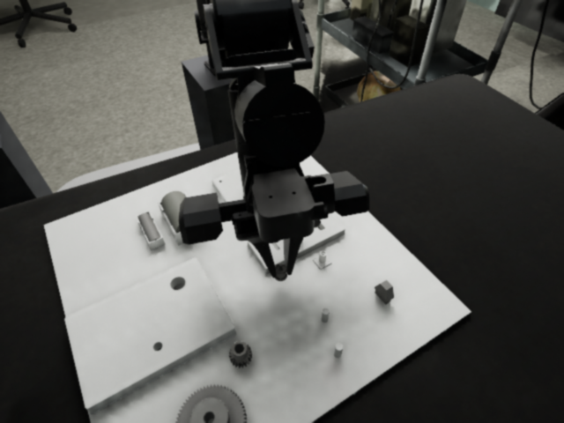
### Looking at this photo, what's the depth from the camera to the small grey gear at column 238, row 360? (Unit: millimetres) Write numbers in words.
Three hundred seventy-six millimetres

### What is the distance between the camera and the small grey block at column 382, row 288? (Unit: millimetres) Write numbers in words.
Four hundred fourteen millimetres

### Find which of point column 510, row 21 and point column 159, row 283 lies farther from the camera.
Point column 510, row 21

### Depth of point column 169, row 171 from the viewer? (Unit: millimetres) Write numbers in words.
Five hundred ninety-one millimetres

